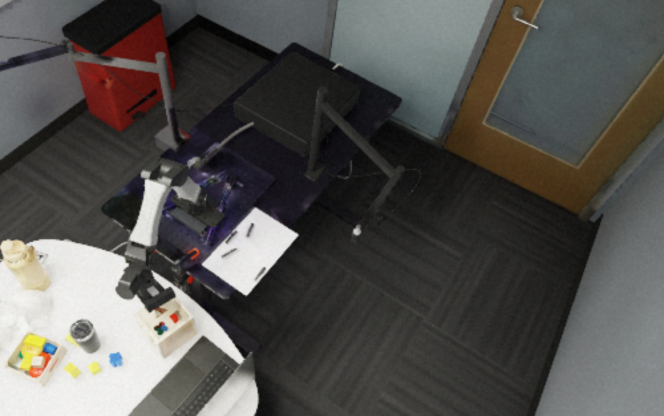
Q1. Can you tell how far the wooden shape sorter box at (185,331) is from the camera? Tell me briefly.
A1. 1.79 meters, roughly.

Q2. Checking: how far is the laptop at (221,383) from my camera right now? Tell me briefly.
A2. Approximately 1.78 meters.

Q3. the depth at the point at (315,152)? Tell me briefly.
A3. The point at (315,152) sits about 2.05 meters away.

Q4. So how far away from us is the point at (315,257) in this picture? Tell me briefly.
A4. It's roughly 2.91 meters from the lens.

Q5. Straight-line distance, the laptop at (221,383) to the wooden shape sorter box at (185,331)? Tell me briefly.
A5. roughly 0.21 meters

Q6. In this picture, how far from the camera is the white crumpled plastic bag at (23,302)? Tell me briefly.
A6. 1.81 meters from the camera.

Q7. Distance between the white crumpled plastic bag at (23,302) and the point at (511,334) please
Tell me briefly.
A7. Estimated: 2.19 meters.

